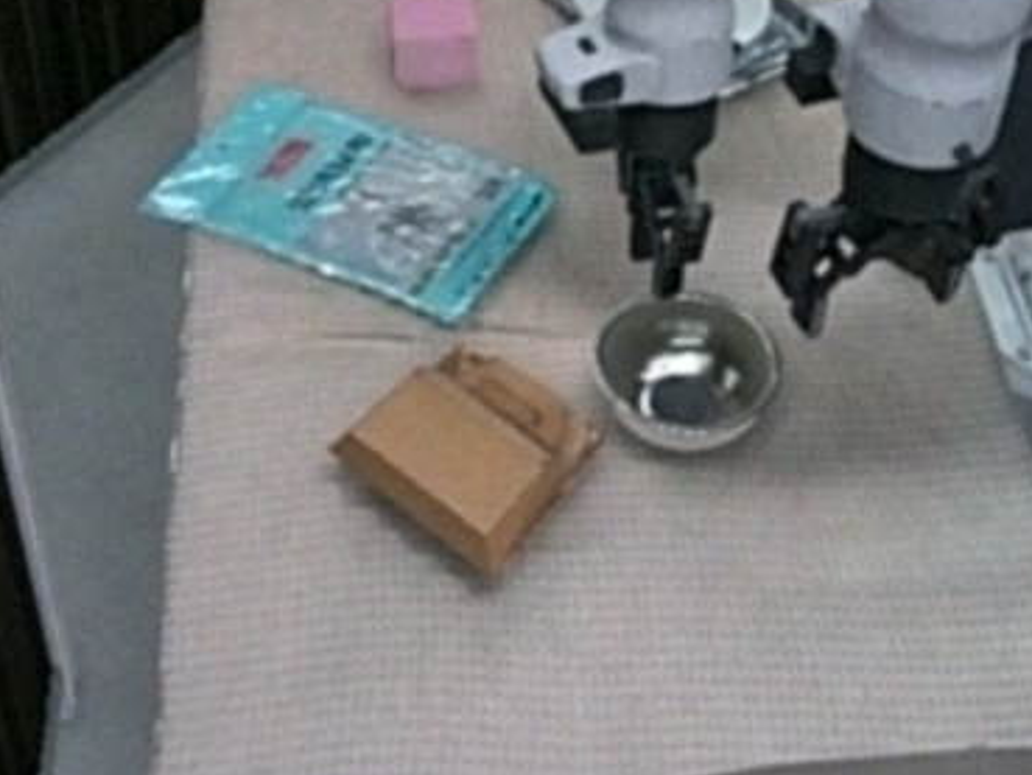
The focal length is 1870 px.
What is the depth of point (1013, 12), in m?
0.97
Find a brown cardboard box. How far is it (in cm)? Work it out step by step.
Pixel: (457, 468)
Edges: (397, 386), (550, 507)
Size in pixels = sqrt((550 - 397)^2 + (507 - 386)^2) = 195 px
Physical size: about 13.4 cm
Depth = focal length * physical size / size in pixels = 1870 * 13.4 / 195 = 128.5 cm
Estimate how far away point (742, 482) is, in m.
1.33
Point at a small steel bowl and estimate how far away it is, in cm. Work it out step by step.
Pixel: (714, 345)
Edges: (623, 303), (746, 426)
Size in pixels = sqrt((746 - 623)^2 + (426 - 303)^2) = 174 px
Physical size: about 13.2 cm
Depth = focal length * physical size / size in pixels = 1870 * 13.2 / 174 = 141.9 cm
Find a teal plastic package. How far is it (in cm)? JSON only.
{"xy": [306, 197], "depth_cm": 148.5}
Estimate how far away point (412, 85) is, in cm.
162.2
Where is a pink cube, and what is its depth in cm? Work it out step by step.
Pixel: (446, 57)
Edges: (389, 38), (477, 35)
Size in pixels = sqrt((477 - 389)^2 + (38 - 35)^2) = 88 px
Physical size: about 7.5 cm
Depth = focal length * physical size / size in pixels = 1870 * 7.5 / 88 = 159.4 cm
